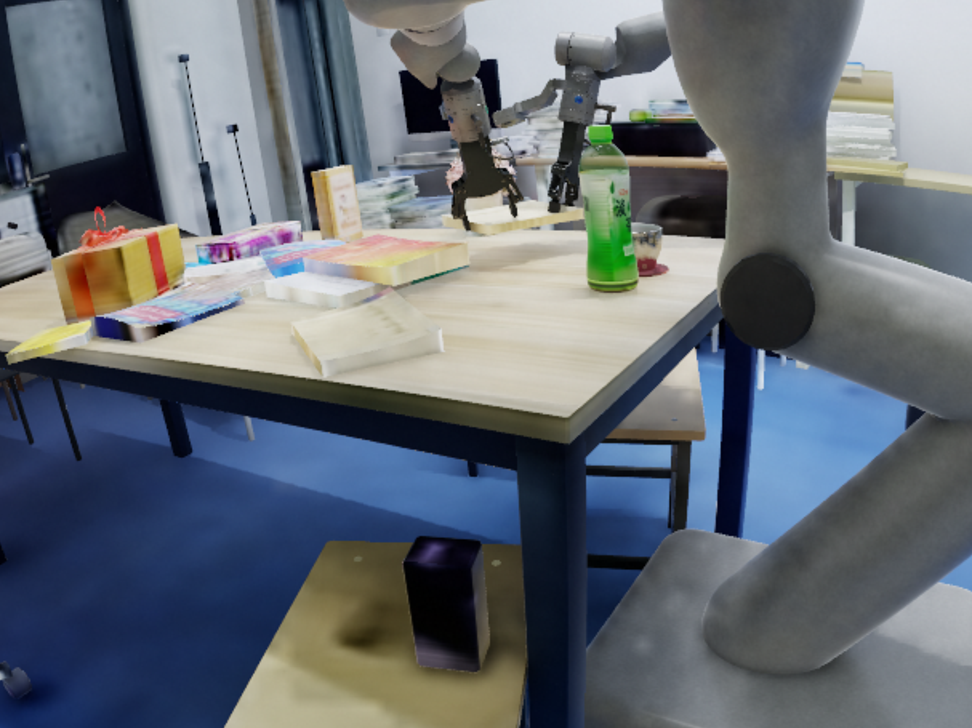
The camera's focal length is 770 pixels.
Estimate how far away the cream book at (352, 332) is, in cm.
87.0
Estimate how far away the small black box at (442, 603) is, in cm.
78.0
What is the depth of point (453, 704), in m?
0.73
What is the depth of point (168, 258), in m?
1.26
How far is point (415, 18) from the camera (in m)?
0.64
